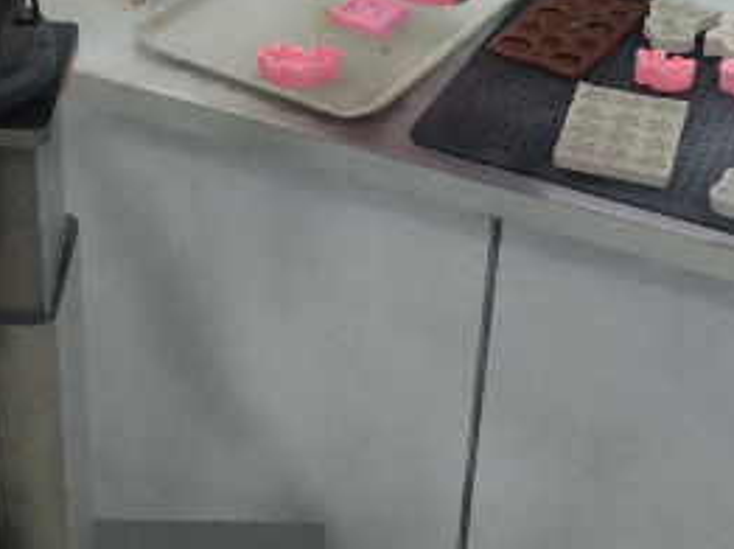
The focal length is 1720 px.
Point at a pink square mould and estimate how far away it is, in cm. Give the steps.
Location: (382, 15)
Opposite edges: (339, 5), (400, 24)
Size in pixels = √((400 - 339)² + (24 - 5)²) = 64 px
True size ≈ 6.5 cm
Distance from the camera = focal length × true size / size in pixels = 1720 × 6.5 / 64 = 174.7 cm
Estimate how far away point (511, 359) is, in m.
1.706
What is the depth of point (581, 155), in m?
1.573
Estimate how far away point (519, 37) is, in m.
1.766
